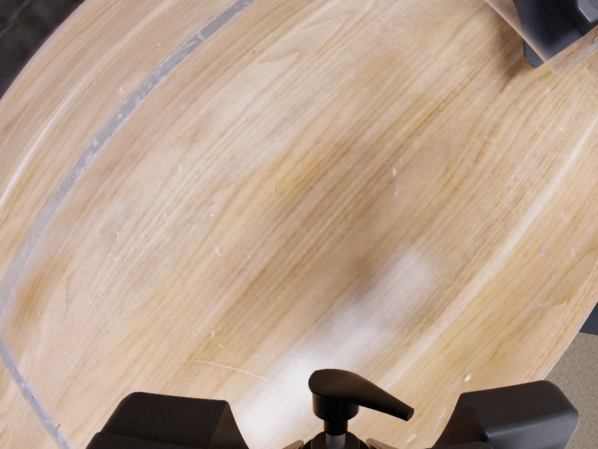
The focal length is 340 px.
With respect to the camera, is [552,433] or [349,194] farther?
[349,194]

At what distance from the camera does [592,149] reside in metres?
0.244

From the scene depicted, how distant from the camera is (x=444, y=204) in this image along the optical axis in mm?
253

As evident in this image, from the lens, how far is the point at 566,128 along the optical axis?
0.251m

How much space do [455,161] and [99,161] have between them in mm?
334

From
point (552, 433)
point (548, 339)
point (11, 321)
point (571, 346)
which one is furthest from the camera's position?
point (571, 346)

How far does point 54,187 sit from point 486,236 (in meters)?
0.427

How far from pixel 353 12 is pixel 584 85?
26.3cm

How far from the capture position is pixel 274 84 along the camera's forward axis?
0.289 m

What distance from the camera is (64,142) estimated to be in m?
0.312

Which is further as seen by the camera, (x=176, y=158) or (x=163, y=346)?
(x=176, y=158)

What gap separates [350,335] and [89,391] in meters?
0.261

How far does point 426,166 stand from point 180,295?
22.9 cm

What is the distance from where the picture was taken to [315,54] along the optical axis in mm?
290

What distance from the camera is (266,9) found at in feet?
1.011

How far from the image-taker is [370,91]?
277 mm

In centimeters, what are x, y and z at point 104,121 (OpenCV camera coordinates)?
(-20.5, -11.3, 30.8)

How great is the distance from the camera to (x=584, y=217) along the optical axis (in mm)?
235

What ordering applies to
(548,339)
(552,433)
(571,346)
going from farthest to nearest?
(571,346)
(548,339)
(552,433)

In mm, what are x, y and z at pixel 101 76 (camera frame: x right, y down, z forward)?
(-228, -176, 321)

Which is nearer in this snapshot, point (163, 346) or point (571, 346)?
point (163, 346)

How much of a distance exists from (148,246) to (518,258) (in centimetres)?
31.7

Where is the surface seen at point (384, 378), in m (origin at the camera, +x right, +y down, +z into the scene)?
(0.065, 0.118, 0.235)
